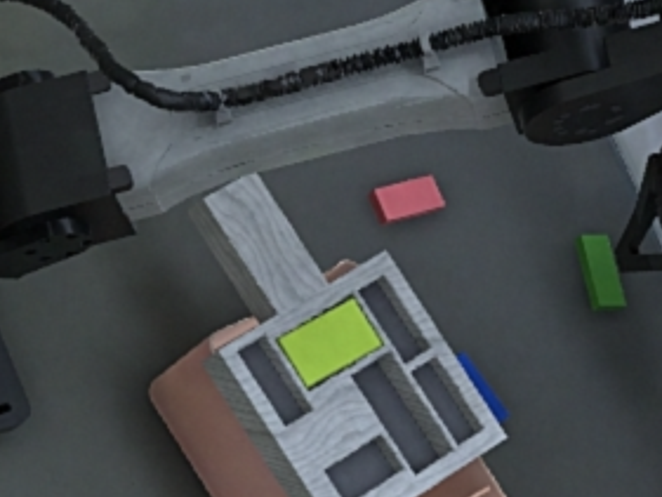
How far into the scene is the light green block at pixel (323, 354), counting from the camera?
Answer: 2.44 metres.
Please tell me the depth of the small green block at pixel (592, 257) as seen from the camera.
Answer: 2.68 metres.
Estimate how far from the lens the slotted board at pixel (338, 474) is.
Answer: 2.42 metres.
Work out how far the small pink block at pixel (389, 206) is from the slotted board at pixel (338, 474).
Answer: 0.23 metres.
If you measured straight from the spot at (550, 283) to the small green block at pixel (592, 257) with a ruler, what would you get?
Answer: 0.03 metres.
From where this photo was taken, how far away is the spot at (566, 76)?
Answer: 2.28 metres.
